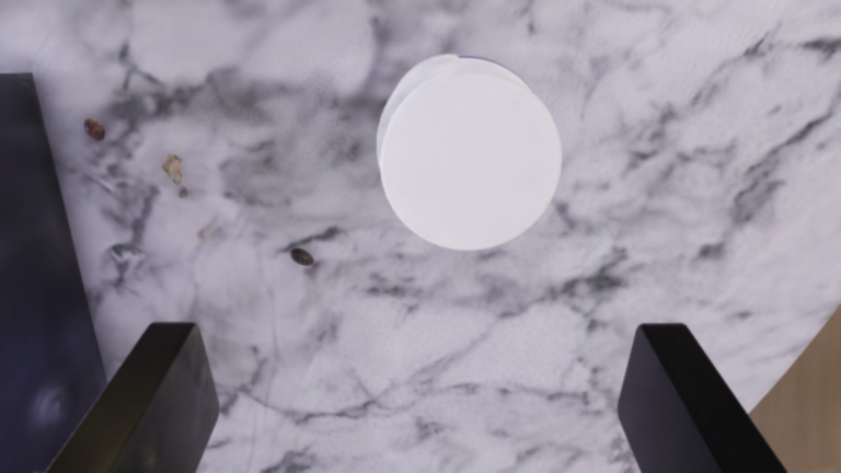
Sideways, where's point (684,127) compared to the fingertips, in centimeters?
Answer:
Right 11.4 centimeters
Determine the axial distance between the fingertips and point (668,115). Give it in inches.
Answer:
5.8 inches
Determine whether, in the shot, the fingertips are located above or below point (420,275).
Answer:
Below
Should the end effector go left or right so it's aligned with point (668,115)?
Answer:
Right
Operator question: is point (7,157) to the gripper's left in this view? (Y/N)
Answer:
Y
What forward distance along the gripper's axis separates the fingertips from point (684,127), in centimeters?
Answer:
14.7 centimeters
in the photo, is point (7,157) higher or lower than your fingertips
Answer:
Higher
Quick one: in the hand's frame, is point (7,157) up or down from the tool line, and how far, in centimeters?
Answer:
Down 1.0 centimeters
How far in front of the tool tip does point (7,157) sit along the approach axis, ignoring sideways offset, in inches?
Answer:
4.6 inches
